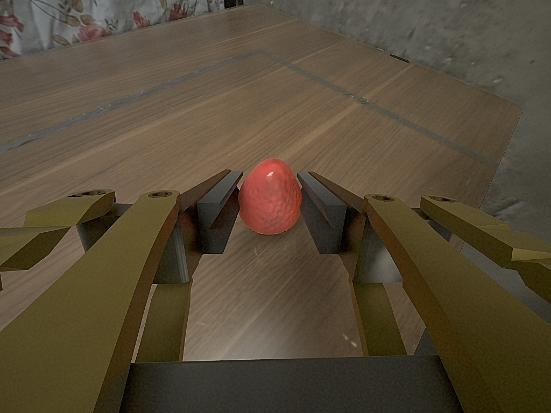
The distance from point (x=329, y=64) to the red strawberry at pixel (x=273, y=196) is 443 millimeters.
Given the red strawberry at pixel (x=273, y=196) and point (x=143, y=186), the farther one from the lens is point (x=143, y=186).
Relative to the camera, point (x=329, y=64) sits at a depth of 404 millimeters.
Looking at point (x=255, y=219) and point (x=126, y=106), the one further back is point (x=126, y=106).
The camera depth at point (x=249, y=24) is 499 millimeters.
Seen from the camera, point (x=249, y=405) lies at a depth of 15 millimeters.
The distance between the lens and point (x=470, y=175) is 257 millimeters.
